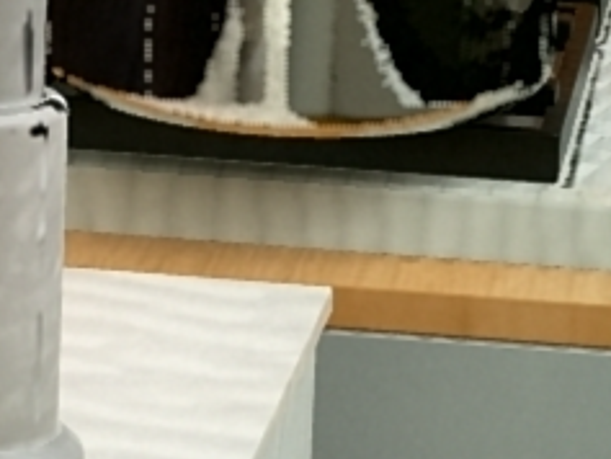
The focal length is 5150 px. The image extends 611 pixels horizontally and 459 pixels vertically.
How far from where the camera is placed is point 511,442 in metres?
1.269

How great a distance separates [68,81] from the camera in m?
1.287

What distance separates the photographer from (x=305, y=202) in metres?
1.291

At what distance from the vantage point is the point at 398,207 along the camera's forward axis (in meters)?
1.288

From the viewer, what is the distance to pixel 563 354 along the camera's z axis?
1261 millimetres
